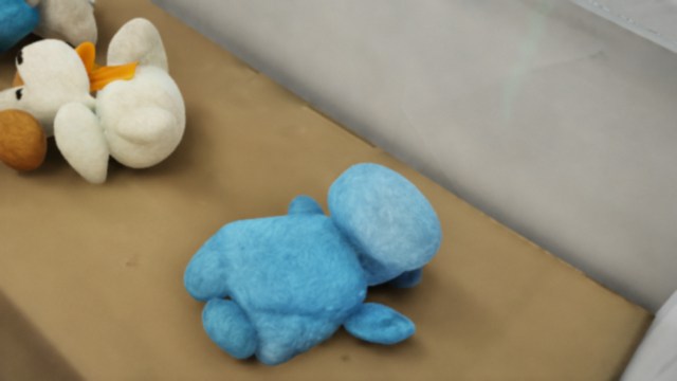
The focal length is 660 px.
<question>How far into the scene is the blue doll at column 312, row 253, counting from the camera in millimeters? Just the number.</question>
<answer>171</answer>
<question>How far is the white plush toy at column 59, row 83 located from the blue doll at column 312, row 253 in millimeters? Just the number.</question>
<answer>96</answer>
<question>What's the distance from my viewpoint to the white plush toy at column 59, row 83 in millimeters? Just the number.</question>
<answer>200</answer>
